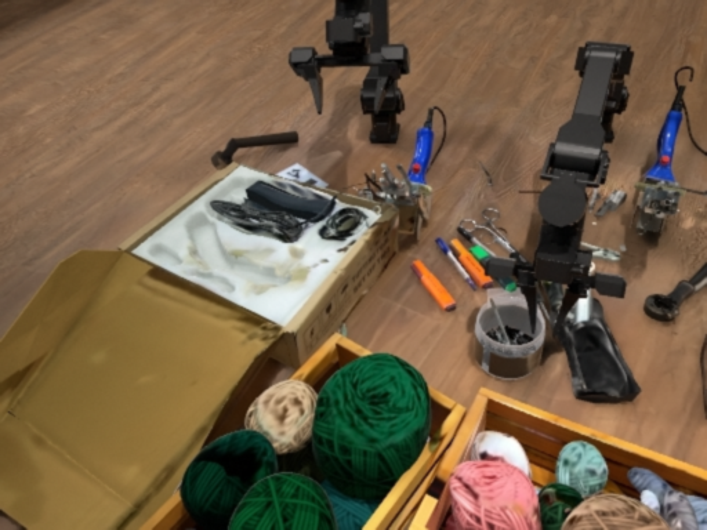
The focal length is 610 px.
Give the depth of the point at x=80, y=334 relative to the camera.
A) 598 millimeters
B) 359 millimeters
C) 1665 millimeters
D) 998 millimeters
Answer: D) 998 millimeters
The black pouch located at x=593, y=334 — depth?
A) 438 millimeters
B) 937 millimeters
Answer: B) 937 millimeters
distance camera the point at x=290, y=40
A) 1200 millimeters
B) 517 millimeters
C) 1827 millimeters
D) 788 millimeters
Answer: C) 1827 millimeters
